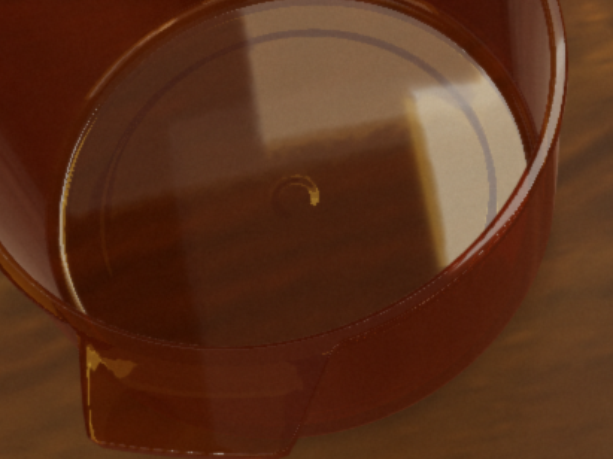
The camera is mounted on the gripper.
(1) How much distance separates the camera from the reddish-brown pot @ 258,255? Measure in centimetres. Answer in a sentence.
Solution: Seen from the camera, the reddish-brown pot @ 258,255 lies at a depth of 23.4 centimetres.
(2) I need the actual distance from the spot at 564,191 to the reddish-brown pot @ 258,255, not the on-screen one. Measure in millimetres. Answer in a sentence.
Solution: Between the spot at 564,191 and the reddish-brown pot @ 258,255, the distance is 48 millimetres.
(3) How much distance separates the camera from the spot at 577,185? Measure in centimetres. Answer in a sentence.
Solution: The distance from the camera to the spot at 577,185 is 23.4 centimetres.
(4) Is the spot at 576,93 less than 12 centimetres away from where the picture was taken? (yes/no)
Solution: no
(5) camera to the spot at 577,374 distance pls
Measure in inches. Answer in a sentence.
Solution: Looking through the camera, the spot at 577,374 is about 8.7 inches away.
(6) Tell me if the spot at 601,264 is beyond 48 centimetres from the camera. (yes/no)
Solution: no
